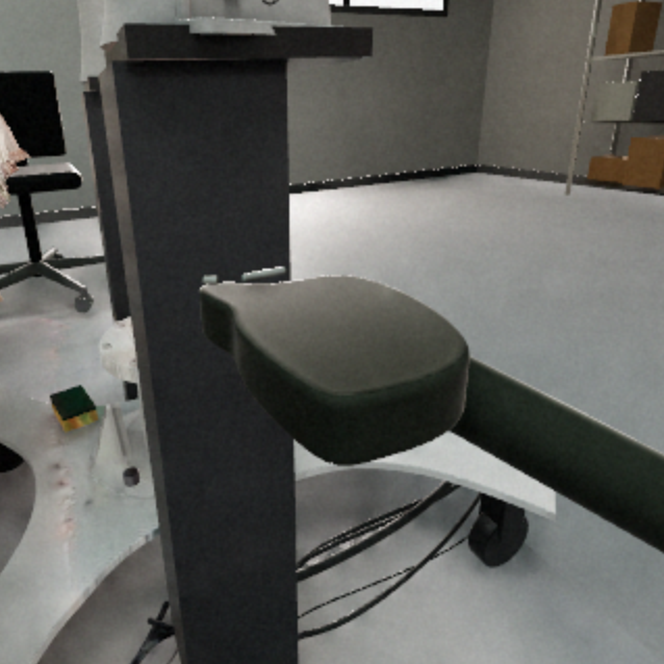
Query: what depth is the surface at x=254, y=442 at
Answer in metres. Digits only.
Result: 0.514
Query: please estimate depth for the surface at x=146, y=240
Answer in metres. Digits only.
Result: 0.375
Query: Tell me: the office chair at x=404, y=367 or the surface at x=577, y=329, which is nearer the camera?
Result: office chair at x=404, y=367
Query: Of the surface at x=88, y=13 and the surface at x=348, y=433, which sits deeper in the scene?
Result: surface at x=88, y=13
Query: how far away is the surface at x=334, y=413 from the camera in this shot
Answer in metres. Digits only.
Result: 0.149
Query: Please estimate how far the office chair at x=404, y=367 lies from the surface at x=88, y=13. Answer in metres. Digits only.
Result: 0.853
